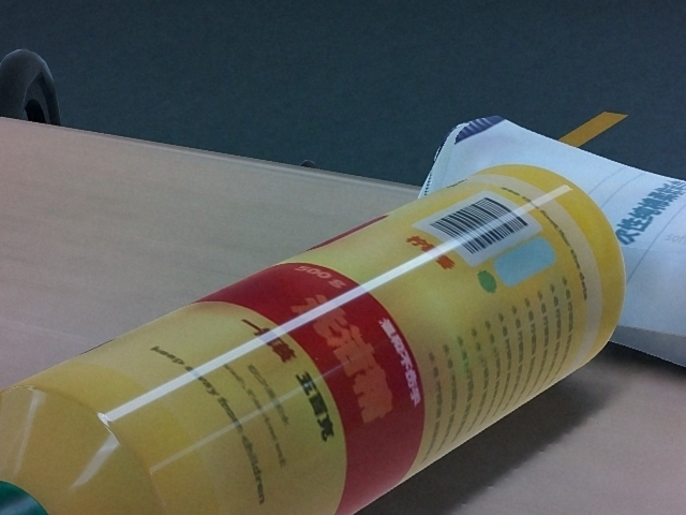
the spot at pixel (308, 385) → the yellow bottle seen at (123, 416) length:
0.050 m
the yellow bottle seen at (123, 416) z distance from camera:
0.401 m
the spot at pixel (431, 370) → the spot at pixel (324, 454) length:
0.044 m
